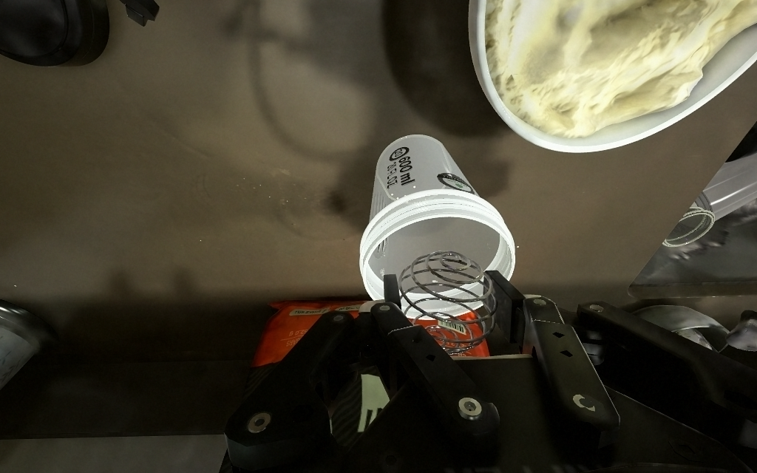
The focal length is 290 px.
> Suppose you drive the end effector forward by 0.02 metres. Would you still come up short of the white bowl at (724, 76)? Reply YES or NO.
YES
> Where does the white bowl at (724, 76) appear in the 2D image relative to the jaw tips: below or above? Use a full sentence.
In the 2D image, the white bowl at (724, 76) is above the jaw tips.
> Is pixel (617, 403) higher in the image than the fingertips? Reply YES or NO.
NO.
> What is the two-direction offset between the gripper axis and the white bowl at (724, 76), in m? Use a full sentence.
For a straight-on approach to the white bowl at (724, 76), shift the end effector 0.164 metres to the right and 0.117 metres up.
